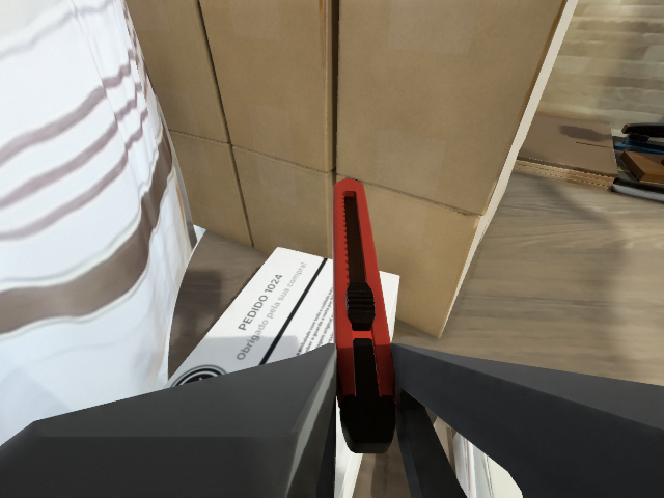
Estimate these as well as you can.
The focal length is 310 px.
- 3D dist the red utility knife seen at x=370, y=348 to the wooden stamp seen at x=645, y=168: 0.586 m
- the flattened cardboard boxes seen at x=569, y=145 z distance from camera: 0.534 m
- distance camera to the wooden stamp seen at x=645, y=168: 0.450 m
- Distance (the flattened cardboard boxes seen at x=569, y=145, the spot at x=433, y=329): 0.477 m
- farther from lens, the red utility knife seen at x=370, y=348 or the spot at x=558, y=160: the spot at x=558, y=160
